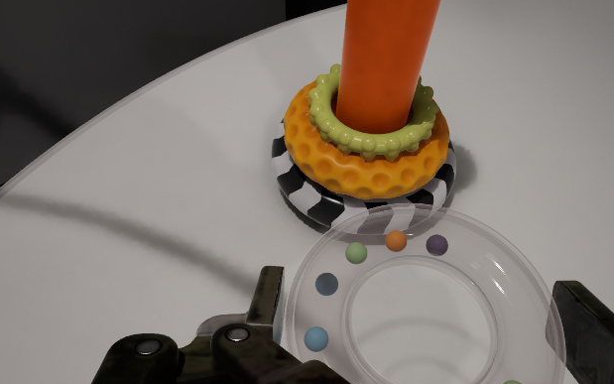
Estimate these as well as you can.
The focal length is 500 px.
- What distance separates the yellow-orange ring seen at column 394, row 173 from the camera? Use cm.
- 24.1 centimeters
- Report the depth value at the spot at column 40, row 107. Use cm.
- 159.5 centimeters
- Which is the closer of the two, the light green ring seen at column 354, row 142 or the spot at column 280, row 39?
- the light green ring seen at column 354, row 142
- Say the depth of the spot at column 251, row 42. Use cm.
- 38.1 centimeters
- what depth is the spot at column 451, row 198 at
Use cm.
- 28.8 centimeters
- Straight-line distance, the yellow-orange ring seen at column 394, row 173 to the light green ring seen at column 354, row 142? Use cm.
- 2.4 centimeters
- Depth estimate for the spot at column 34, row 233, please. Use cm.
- 27.2 centimeters
